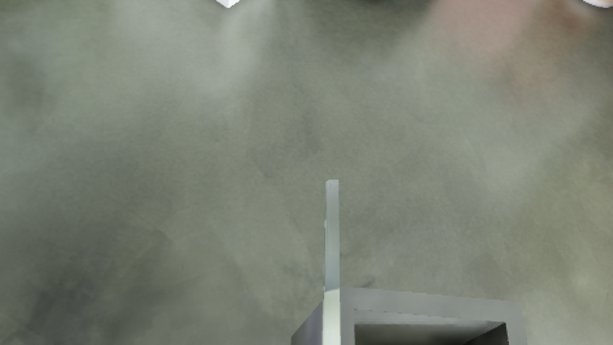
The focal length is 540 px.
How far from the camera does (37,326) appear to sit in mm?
308

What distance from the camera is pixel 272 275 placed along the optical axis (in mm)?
355

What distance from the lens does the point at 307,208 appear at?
38.7 centimetres

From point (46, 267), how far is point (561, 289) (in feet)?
1.150

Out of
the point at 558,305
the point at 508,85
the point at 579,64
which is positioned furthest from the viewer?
the point at 579,64

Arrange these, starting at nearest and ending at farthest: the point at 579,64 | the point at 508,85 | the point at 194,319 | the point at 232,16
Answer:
the point at 194,319
the point at 232,16
the point at 508,85
the point at 579,64

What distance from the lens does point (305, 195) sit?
0.393 meters

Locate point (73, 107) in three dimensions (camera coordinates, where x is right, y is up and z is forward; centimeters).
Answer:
(-16.5, 4.6, 38.8)

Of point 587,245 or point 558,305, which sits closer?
point 558,305

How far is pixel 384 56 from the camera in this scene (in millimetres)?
491

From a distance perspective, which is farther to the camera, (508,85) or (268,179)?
(508,85)

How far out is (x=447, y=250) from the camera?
1.296ft

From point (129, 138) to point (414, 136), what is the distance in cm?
22.3

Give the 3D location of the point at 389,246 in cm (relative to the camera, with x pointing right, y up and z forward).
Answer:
(5.9, -5.3, 38.6)

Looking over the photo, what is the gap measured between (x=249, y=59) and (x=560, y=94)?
30.3cm

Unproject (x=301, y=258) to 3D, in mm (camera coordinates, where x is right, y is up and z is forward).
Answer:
(-3, -57, 366)

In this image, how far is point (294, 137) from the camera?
419 mm

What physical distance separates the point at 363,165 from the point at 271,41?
141 millimetres

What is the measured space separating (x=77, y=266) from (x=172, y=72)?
6.61 inches

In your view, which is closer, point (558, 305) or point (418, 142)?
point (558, 305)

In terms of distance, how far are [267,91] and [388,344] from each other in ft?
0.780

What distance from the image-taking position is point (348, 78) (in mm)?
466

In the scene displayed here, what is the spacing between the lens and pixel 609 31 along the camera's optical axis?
23.60 inches
